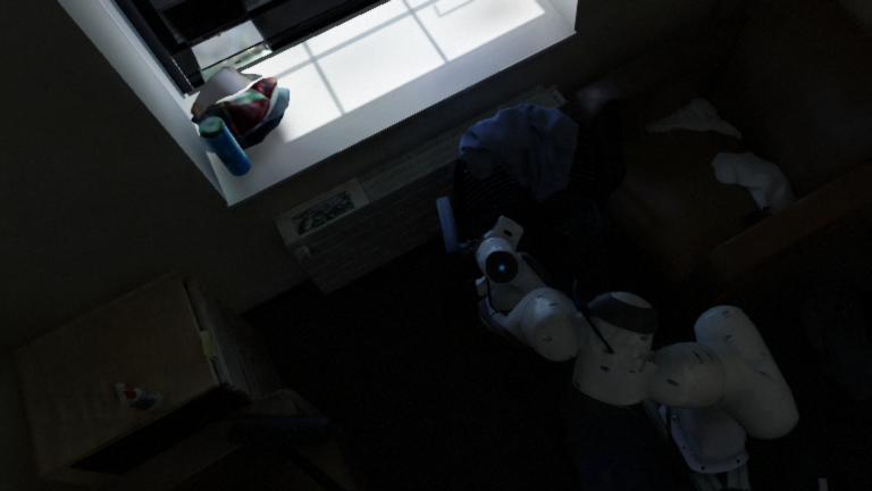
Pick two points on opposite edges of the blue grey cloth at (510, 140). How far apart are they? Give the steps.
Real span ≈ 32.0 cm
Edges: (472, 126), (572, 164)
Span in the image = sqrt((572 - 472)^2 + (164 - 126)^2) = 107 px
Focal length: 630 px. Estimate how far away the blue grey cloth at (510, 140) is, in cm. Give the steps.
Depth = focal length * real span / span in the image = 630 * 32.0 / 107 = 188.4 cm
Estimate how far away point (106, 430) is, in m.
1.712
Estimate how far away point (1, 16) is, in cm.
118.4
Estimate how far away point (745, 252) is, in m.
1.765
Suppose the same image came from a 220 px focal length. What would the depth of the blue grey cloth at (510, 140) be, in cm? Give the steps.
Depth = focal length * real span / span in the image = 220 * 32.0 / 107 = 65.8 cm
